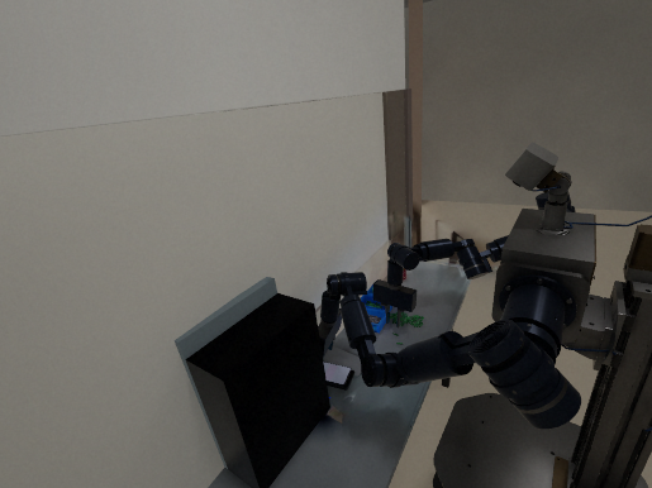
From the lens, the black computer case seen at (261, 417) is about 0.755 m away.
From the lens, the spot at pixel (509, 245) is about 0.731 m away.
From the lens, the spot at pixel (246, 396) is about 0.702 m away.
